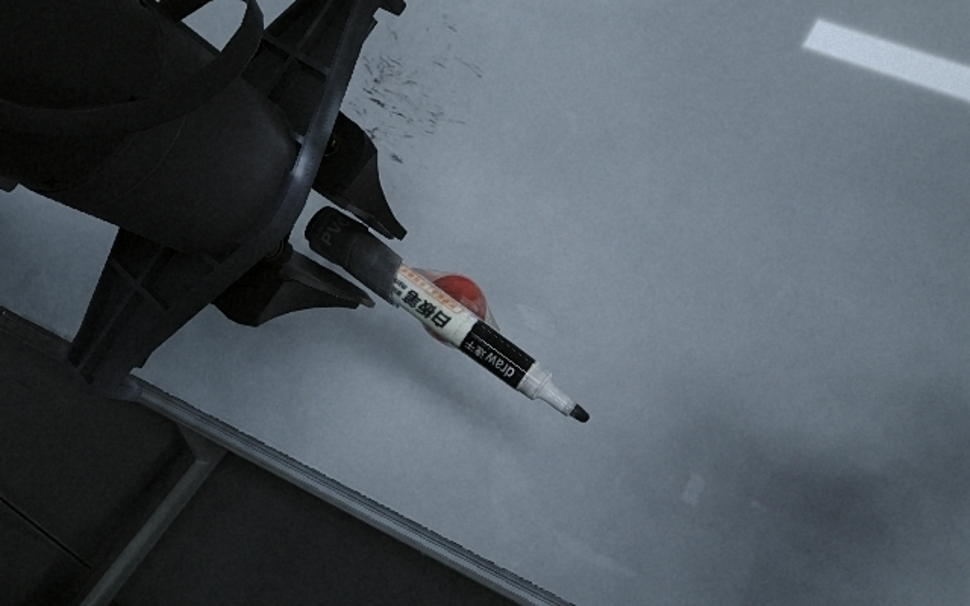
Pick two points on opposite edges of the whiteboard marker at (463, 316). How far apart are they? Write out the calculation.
Physical size ≈ 11.7 cm
Opposite edges: (318, 211), (551, 380)
Apparent size = √((551 - 318)² + (380 - 211)²) = 288 px
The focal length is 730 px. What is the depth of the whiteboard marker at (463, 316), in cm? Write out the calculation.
Distance = focal length × physical size / apparent size = 730 × 11.7 / 288 = 29.7 cm
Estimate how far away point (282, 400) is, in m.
0.461
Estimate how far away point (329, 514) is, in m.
1.136
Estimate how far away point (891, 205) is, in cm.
31.0
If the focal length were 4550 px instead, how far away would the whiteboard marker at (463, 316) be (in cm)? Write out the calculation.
Distance = focal length × physical size / apparent size = 4550 × 11.7 / 288 = 184.8 cm
